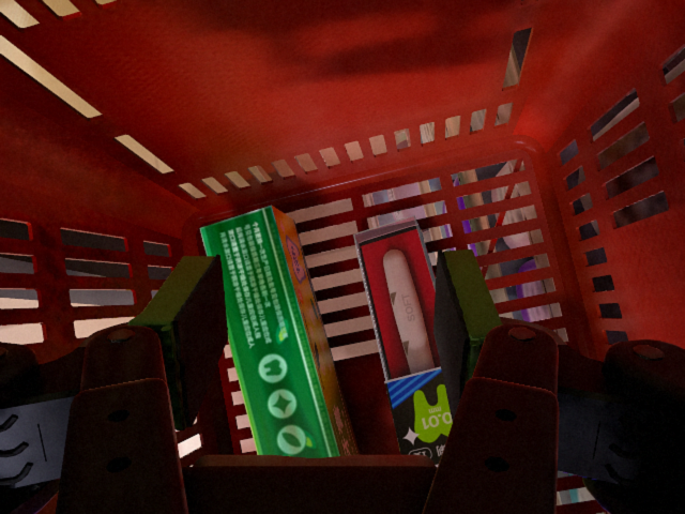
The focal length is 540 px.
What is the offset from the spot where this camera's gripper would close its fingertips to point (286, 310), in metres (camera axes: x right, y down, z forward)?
(-0.026, 0.018, 0.147)

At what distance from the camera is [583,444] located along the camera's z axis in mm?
88

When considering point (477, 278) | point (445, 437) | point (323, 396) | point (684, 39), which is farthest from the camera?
point (323, 396)

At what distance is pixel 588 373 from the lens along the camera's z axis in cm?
9.0

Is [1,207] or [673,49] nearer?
[673,49]

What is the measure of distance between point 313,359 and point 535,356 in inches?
8.17

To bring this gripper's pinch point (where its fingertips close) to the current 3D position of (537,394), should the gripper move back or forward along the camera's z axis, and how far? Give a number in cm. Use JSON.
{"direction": "back", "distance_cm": 7.3}

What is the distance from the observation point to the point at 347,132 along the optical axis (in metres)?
0.284

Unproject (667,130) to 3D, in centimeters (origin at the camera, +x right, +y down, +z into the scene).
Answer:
(12.0, -4.7, 20.1)

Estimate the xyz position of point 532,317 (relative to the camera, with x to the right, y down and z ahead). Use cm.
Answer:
(18.0, 5.7, 51.6)

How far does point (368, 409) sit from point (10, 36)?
25.7 centimetres

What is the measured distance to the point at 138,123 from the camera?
0.240 meters

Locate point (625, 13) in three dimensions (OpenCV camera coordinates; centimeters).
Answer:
(10.8, -9.3, 20.7)

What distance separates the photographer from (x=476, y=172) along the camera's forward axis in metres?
0.575

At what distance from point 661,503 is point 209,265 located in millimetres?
99

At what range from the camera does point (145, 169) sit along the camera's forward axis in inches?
11.13

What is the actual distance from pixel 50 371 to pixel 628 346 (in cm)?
9.6

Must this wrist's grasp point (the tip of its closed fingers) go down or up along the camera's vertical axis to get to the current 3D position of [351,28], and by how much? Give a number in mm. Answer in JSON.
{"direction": "up", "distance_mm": 96}

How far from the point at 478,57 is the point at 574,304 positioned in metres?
0.160

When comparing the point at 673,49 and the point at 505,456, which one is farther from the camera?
the point at 673,49

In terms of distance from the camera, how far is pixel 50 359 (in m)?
0.225

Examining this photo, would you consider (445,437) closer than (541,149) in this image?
Yes

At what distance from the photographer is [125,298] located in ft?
2.720

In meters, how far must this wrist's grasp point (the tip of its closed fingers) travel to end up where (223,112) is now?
0.136

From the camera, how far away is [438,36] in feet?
0.716

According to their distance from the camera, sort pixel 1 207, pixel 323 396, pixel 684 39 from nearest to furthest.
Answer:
pixel 684 39 < pixel 1 207 < pixel 323 396

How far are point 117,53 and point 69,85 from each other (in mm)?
27
